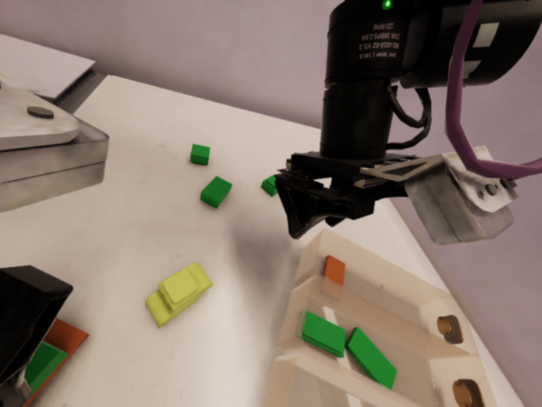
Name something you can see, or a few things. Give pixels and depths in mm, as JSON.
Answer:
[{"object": "translucent container", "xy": [389, 280], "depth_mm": 331}, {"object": "yellow green toy brick", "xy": [193, 274], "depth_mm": 223}]

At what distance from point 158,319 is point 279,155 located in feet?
1.31

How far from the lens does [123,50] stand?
47.5 cm

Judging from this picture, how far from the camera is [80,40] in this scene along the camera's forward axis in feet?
1.48

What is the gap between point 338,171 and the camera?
157mm

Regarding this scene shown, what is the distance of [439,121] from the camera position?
1.512 feet

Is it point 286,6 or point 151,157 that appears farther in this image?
point 286,6

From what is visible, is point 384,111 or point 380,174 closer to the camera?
point 380,174

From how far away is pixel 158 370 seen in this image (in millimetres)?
194

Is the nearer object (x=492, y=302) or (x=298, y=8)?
(x=492, y=302)

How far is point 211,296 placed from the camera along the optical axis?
0.25 m

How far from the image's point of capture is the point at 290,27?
0.49 m

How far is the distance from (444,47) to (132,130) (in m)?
0.46

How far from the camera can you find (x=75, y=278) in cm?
21.6

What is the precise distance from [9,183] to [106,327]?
0.684 ft

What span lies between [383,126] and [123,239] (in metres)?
0.31

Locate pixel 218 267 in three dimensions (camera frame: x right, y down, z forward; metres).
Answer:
(-0.072, 0.088, 0.275)

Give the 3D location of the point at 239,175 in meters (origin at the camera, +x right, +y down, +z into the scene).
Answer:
(-0.064, -0.056, 0.404)
